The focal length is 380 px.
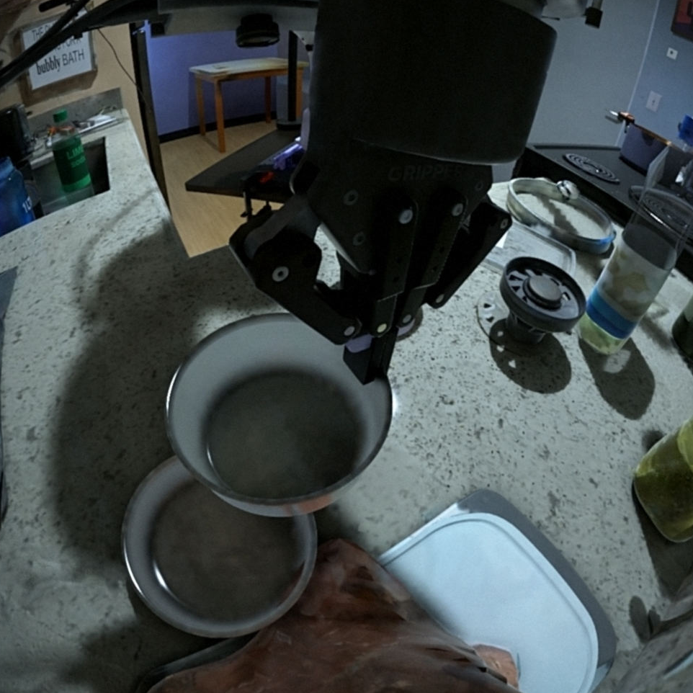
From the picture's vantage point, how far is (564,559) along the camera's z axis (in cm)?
22.0

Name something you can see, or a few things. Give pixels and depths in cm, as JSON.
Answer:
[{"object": "silver bowl", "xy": [276, 387], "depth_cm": 23.1}, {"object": "green soda bottle", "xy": [78, 186], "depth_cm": 78.6}, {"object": "cooking oil bottle", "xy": [686, 181], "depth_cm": 21.9}, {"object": "silver ring", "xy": [581, 233], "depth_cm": 52.0}, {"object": "white flat board", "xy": [468, 562], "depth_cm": 22.3}]

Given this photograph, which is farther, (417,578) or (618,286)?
(618,286)

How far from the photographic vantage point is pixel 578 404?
329 mm

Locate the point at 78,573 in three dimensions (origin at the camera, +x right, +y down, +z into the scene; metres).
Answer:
(-0.199, 0.167, 0.198)

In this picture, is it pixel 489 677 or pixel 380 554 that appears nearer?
pixel 489 677

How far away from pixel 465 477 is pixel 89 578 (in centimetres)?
29.9

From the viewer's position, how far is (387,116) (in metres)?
0.084

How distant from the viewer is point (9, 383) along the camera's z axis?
0.298 meters

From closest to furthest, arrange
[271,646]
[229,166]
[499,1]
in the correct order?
[499,1] < [271,646] < [229,166]

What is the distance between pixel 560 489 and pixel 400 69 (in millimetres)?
317

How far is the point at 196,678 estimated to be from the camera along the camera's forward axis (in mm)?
148

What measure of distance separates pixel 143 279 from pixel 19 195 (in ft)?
1.535

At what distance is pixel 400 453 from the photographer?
0.290 meters

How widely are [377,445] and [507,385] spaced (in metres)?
0.227

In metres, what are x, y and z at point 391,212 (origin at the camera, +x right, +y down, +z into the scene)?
(0.014, -0.043, 0.116)

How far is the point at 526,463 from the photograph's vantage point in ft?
0.938

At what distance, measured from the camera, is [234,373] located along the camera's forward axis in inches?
8.93
